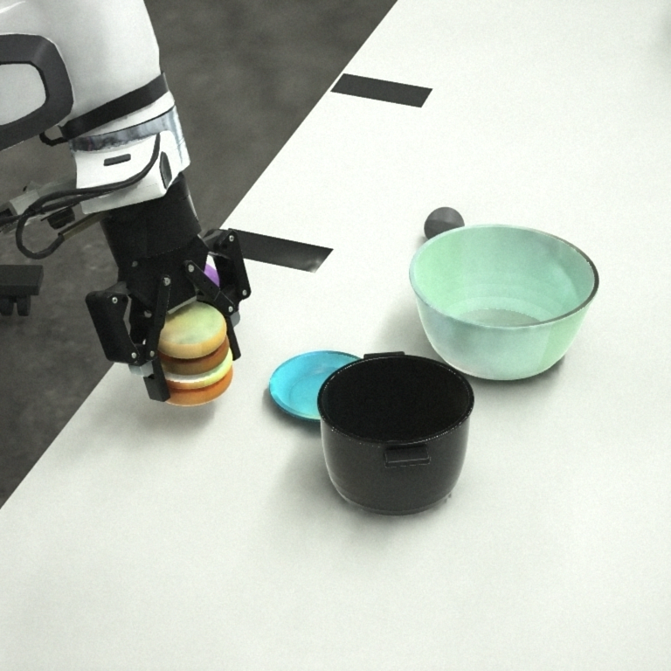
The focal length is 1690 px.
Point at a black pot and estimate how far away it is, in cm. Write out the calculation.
Location: (414, 436)
Edges: (378, 514), (403, 351)
Apparent size = √((403 - 378)² + (514 - 351)²) = 165 px
True size ≈ 13.3 cm
Depth = focal length × true size / apparent size = 1690 × 13.3 / 165 = 136.2 cm
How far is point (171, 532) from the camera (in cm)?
127.9
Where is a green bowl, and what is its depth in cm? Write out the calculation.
Location: (469, 273)
Edges: (416, 301), (592, 301)
Apparent size = 592 - 416 = 176 px
True size ≈ 14.6 cm
Depth = focal length × true size / apparent size = 1690 × 14.6 / 176 = 140.2 cm
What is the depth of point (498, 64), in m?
1.954
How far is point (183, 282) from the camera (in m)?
1.338
